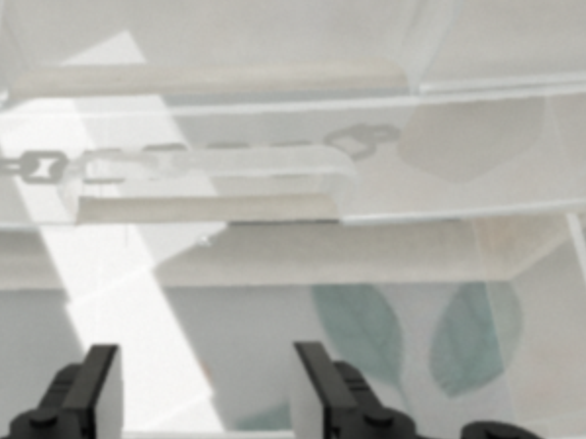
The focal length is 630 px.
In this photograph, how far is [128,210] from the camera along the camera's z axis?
0.165m

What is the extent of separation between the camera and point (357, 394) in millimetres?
137

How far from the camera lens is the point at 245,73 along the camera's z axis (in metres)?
0.113

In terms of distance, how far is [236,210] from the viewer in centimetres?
16.9

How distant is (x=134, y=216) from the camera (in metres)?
0.165

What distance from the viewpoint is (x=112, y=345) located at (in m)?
0.146

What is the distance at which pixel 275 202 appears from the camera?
0.171 m

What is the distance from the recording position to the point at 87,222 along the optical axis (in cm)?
16.4
